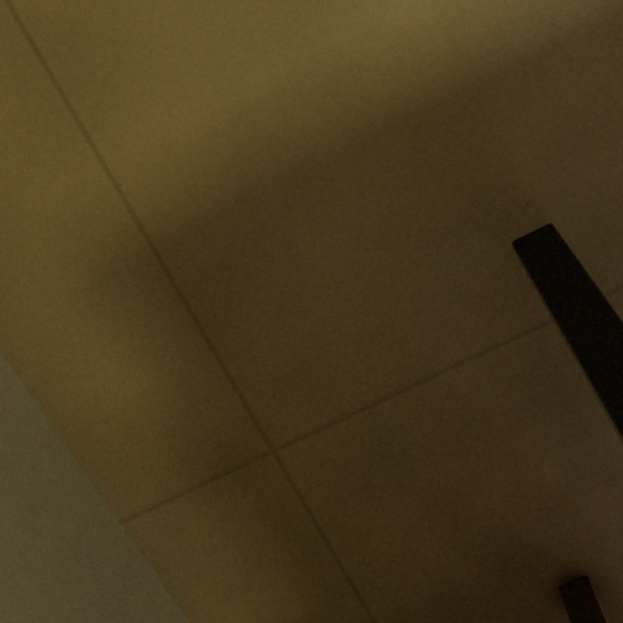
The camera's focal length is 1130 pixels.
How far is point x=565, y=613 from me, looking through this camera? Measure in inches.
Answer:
50.7
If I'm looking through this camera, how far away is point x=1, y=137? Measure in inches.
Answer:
42.3
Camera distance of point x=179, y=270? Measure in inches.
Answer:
44.5
